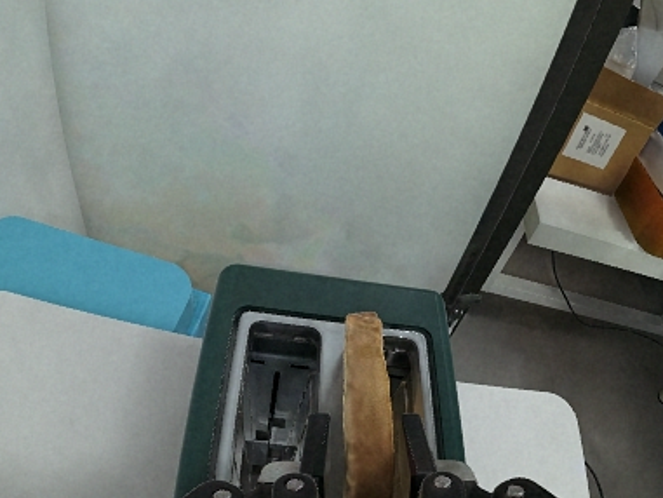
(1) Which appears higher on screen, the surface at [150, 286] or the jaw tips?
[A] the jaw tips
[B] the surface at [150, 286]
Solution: [B] the surface at [150, 286]
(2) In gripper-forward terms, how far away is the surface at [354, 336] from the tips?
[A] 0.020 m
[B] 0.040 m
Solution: [A] 0.020 m
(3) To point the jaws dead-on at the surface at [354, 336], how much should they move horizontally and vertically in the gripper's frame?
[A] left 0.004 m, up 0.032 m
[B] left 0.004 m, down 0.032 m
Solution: [A] left 0.004 m, up 0.032 m
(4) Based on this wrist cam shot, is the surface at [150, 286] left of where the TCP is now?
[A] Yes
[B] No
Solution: [A] Yes
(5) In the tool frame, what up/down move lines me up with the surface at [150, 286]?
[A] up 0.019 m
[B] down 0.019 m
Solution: [B] down 0.019 m
